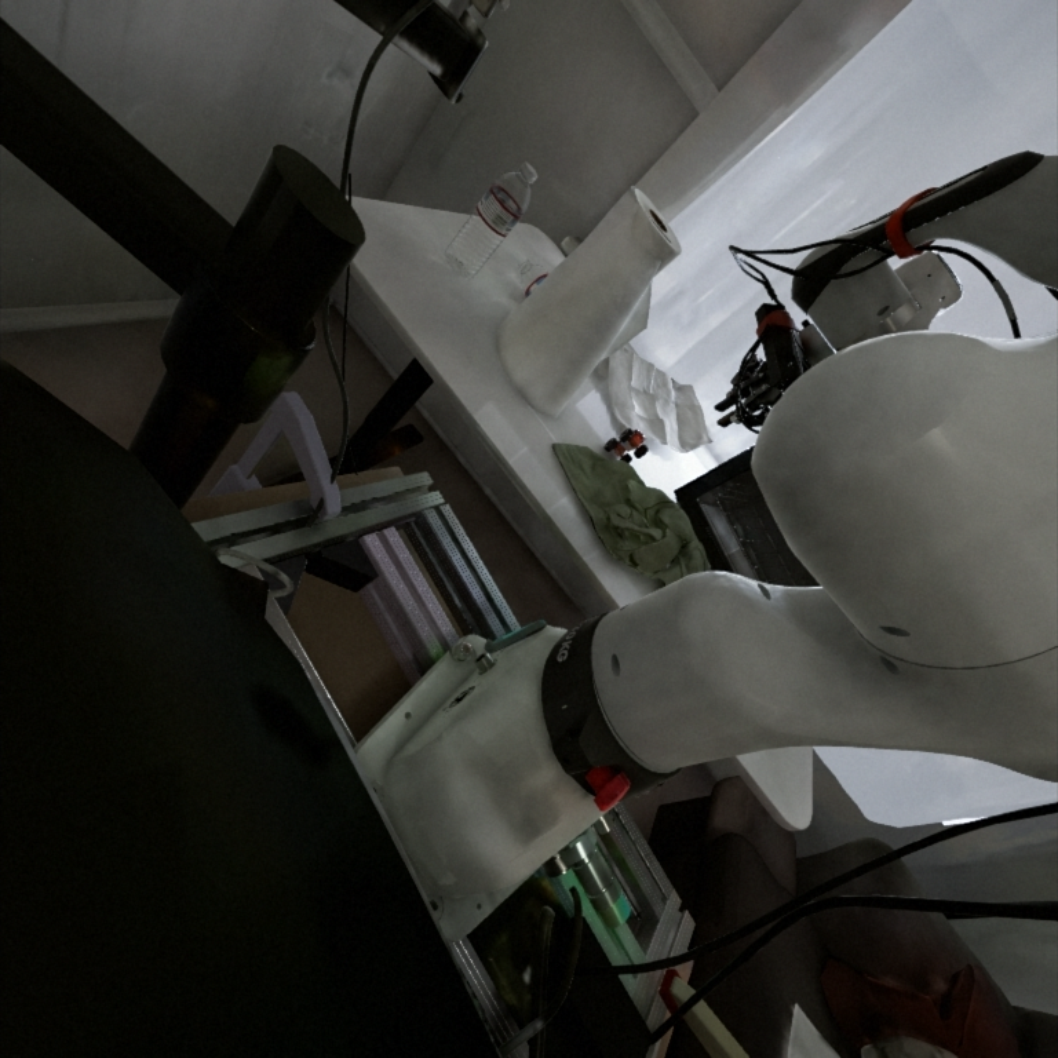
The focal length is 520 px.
1. In the real world, how wide is the water bottle @ (x=480, y=236)?
1: 3.5 cm
2: 6.1 cm
2
2. what is distance of the white paper towel sheet to the camera
1: 266.1 cm
2: 119.1 cm
3: 79.7 cm
4: 178.0 cm
2
3. Tell me how far into the scene the white paper towel roll @ (x=595, y=287) sits, measured from the camera.
1: 41.0 cm
2: 79.5 cm
2
